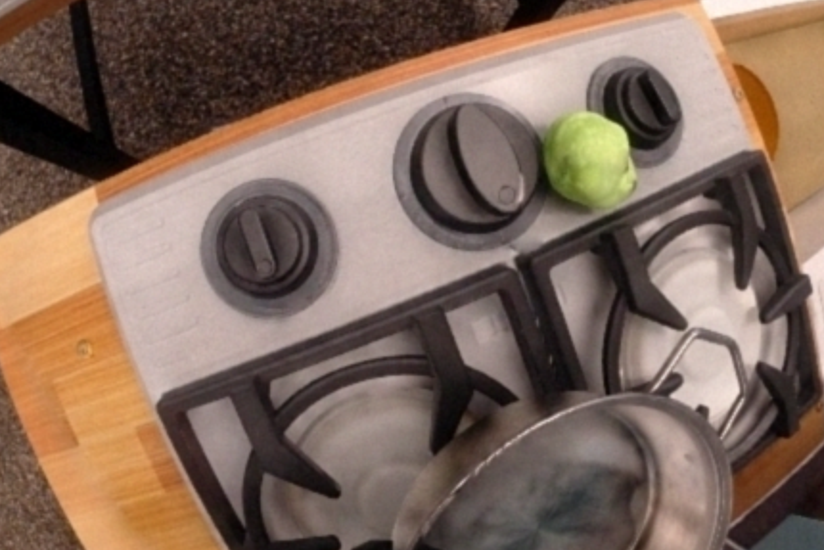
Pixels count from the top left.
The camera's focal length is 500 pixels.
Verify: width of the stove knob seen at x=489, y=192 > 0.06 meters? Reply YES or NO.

NO.

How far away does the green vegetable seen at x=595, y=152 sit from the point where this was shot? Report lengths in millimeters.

152 millimeters.

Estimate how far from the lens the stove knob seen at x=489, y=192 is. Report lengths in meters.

0.157 meters.

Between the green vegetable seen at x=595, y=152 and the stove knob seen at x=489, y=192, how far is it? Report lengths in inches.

1.5 inches.

